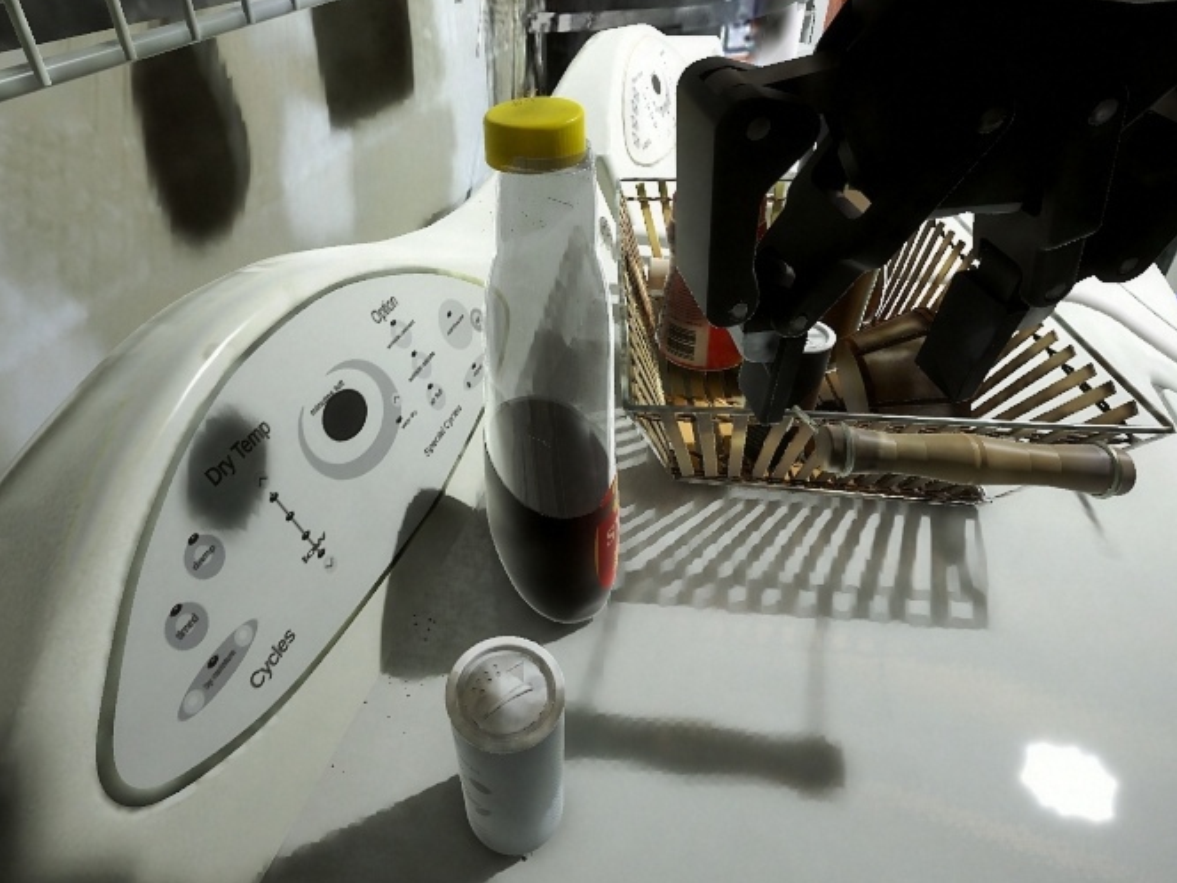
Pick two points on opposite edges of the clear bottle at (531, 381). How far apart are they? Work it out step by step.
Physical span ≈ 5.8 cm
Edges: (484, 383), (613, 380)
Apparent span = √((613 - 484)² + (383 - 380)²) = 129 px
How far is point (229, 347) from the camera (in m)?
0.31
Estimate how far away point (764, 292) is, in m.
0.18
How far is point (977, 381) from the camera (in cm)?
21.0
